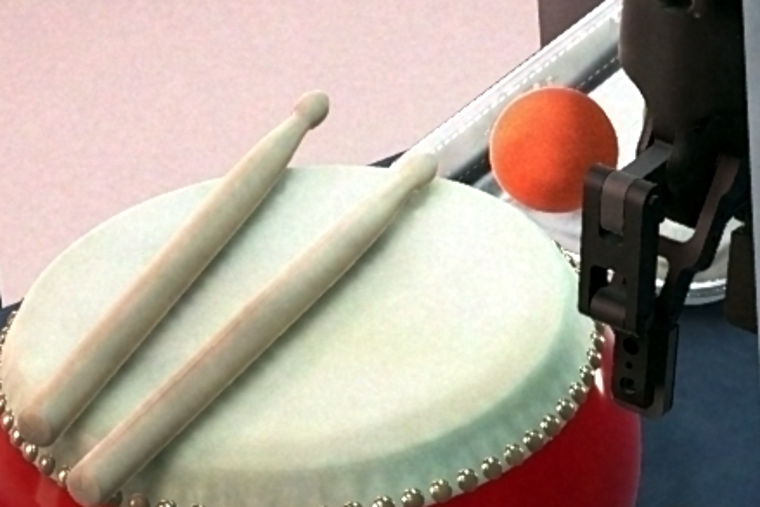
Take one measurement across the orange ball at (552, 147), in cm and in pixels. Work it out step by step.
Real size ≈ 5.3 cm
Opposite edges: (510, 195), (594, 100)
Apparent size = sqrt((594 - 510)^2 + (195 - 100)^2) = 127 px
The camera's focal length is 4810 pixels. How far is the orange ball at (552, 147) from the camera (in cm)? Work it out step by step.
Depth = focal length * real size / apparent size = 4810 * 5.3 / 127 = 200.7 cm
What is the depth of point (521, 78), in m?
2.101
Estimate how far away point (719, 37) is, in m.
1.614
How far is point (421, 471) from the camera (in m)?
1.686
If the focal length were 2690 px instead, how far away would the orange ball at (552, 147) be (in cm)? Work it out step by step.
Depth = focal length * real size / apparent size = 2690 * 5.3 / 127 = 112.3 cm
